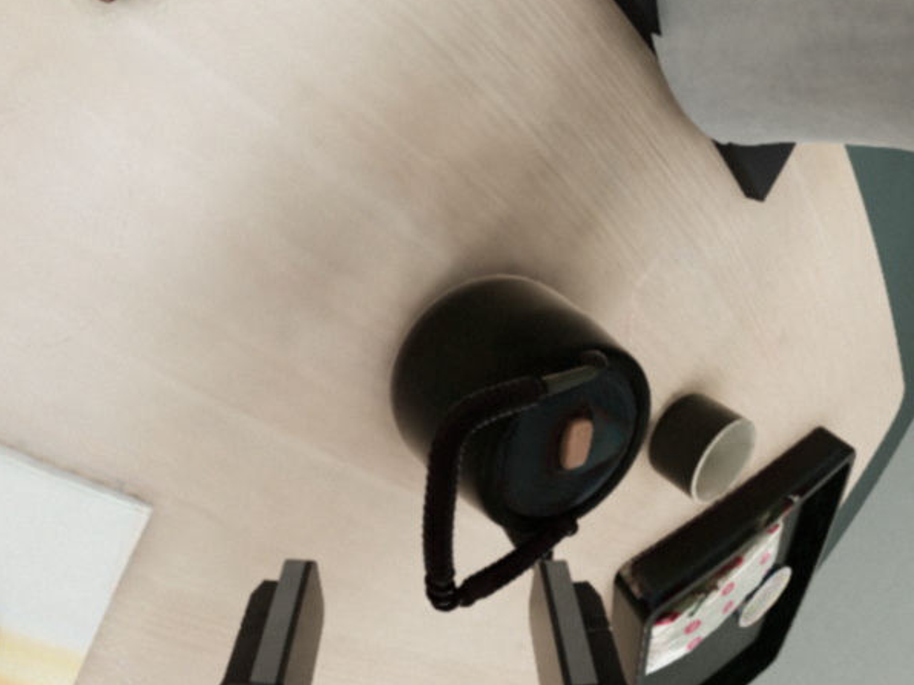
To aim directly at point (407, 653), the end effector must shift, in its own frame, down.
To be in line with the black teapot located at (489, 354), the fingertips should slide 20 millimetres to the right.
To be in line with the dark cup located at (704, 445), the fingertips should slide 150 millimetres to the right.
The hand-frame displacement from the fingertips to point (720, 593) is 213 millimetres to the right, 213 millimetres down and 172 millimetres forward.
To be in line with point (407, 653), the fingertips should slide 15 millimetres to the left.
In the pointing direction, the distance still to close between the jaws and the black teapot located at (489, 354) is 83 millimetres.
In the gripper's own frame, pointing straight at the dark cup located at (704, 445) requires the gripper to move down.
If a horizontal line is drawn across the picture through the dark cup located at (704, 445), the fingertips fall below it.
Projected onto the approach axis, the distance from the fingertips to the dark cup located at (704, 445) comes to 154 millimetres.
